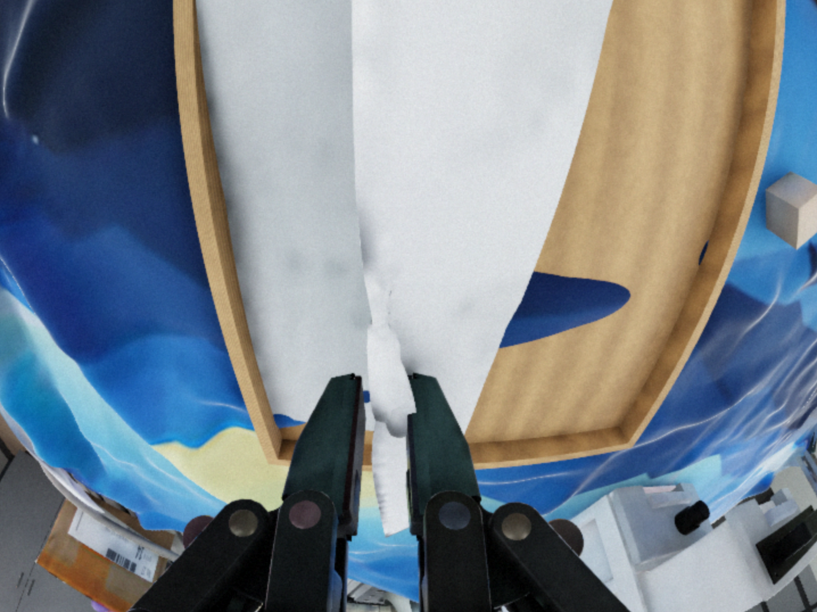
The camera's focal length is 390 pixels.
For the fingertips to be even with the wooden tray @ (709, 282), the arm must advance 7 cm.
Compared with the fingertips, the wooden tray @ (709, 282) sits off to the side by 17 cm to the right.
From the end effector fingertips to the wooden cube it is 24 cm.
